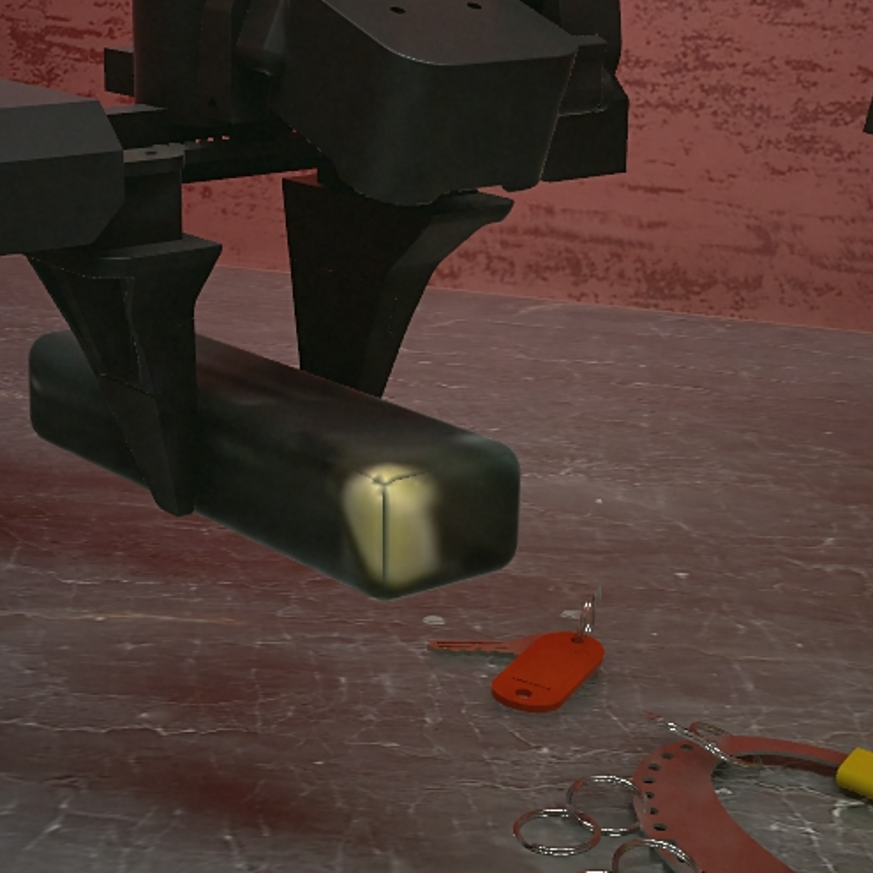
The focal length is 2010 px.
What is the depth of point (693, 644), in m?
0.646
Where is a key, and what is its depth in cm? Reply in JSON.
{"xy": [517, 648], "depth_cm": 62.5}
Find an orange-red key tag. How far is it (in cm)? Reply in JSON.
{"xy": [521, 690], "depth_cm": 59.4}
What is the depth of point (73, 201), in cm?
39.8
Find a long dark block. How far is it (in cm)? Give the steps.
Pixel: (293, 429)
Edge pixels: (199, 434), (518, 548)
Size in the image = sqrt((518 - 199)^2 + (548 - 434)^2) = 339 px
True size ≈ 7.8 cm
Distance = focal length * true size / size in the image = 2010 * 7.8 / 339 = 46.2 cm
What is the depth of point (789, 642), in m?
0.653
